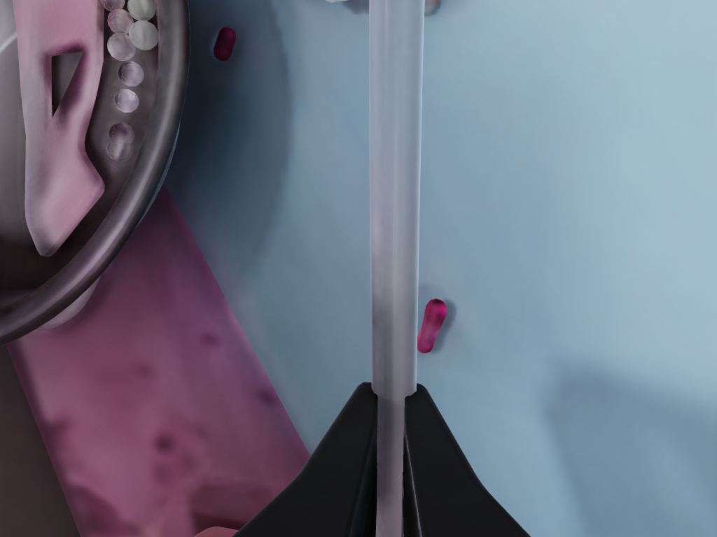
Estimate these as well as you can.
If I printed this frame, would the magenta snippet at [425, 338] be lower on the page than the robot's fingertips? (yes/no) No.
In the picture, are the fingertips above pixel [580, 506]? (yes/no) Yes.
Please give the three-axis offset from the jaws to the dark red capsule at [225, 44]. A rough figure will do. Move the gripper 5 centimetres to the left, 3 centimetres up and 11 centimetres forward.
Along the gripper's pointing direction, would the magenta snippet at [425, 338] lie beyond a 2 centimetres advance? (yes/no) yes
